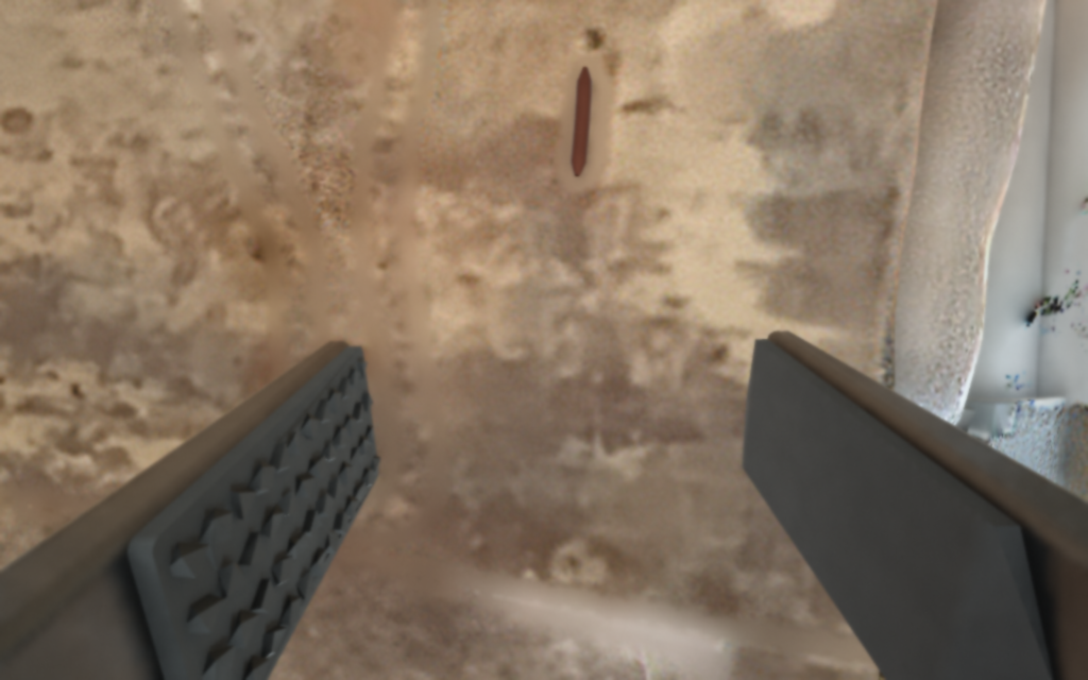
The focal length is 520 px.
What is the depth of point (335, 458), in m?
0.076
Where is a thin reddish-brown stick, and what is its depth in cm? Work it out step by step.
Position in the image: (587, 100)
Edge pixels: (577, 176), (585, 67)
Apparent span = sqrt((585 - 577)**2 + (176 - 67)**2) = 109 px
Physical span ~ 3.3 cm
Depth = focal length * physical span / apparent span = 520 * 3.3 / 109 = 15.7 cm
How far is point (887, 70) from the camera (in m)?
0.152
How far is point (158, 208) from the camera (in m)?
0.175
